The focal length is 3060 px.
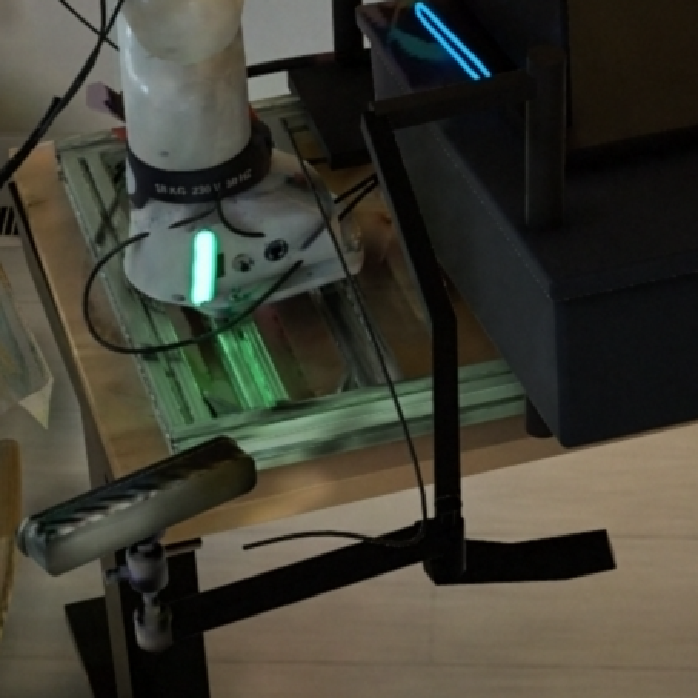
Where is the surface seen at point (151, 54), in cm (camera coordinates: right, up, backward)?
(-16.7, 24.9, -259.4)

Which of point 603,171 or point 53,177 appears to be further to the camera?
point 53,177

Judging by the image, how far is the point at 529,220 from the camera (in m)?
2.585

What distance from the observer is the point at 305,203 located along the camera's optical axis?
280.8 centimetres

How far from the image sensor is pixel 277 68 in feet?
10.023

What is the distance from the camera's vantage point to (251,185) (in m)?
2.770

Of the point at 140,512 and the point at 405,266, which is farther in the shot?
the point at 405,266

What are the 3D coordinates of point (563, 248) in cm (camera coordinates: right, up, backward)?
(18.0, 8.4, -255.9)

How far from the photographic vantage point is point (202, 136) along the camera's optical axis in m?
2.716

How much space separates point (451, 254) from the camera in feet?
9.327

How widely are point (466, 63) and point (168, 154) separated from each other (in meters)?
0.308

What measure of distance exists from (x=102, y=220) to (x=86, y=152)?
11.8 centimetres

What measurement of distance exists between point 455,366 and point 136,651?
86.2cm

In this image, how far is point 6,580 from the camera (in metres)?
2.283

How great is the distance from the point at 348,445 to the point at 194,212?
255 millimetres

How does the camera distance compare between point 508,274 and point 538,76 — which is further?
point 508,274

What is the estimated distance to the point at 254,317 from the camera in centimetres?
287.9
